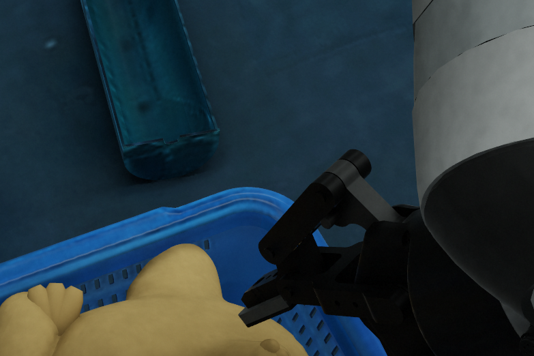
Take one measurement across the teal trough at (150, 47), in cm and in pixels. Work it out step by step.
Real span ~ 6.0 cm
Endpoints: (96, 62), (188, 38)
Apparent span = sqrt((188 - 96)**2 + (62 - 38)**2) = 95 px
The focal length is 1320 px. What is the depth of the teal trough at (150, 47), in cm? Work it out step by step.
Distance = focal length * real span / apparent span = 1320 * 6.0 / 95 = 83.4 cm
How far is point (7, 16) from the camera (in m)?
0.86
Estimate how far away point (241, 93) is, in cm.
83.7
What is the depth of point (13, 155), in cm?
80.3
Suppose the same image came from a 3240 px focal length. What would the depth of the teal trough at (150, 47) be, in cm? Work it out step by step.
Distance = focal length * real span / apparent span = 3240 * 6.0 / 95 = 204.6 cm
